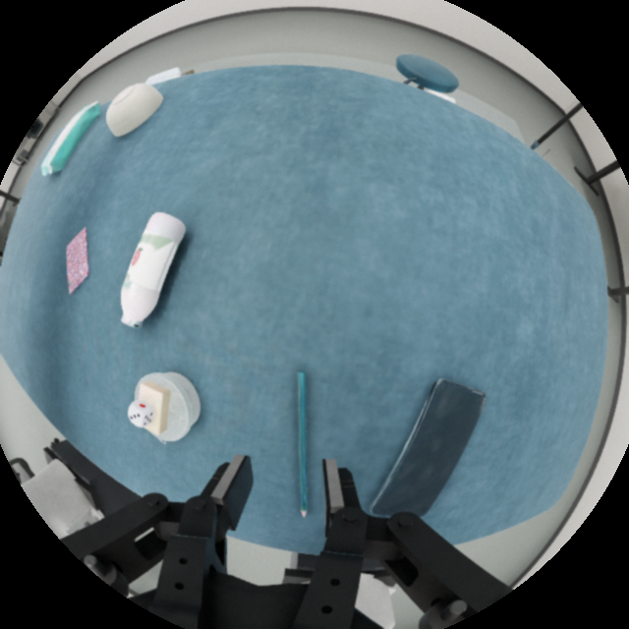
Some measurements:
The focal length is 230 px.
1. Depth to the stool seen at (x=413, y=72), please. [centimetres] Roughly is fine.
Approx. 53cm.
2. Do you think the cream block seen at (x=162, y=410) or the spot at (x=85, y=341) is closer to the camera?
The cream block seen at (x=162, y=410).
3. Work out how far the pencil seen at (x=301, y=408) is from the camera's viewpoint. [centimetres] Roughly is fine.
Approx. 19cm.
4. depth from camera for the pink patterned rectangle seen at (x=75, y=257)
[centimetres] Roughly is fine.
Approx. 20cm.
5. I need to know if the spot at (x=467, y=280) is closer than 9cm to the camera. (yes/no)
No.
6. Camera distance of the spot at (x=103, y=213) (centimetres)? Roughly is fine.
Approx. 21cm.
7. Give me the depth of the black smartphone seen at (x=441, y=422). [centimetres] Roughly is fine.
Approx. 19cm.
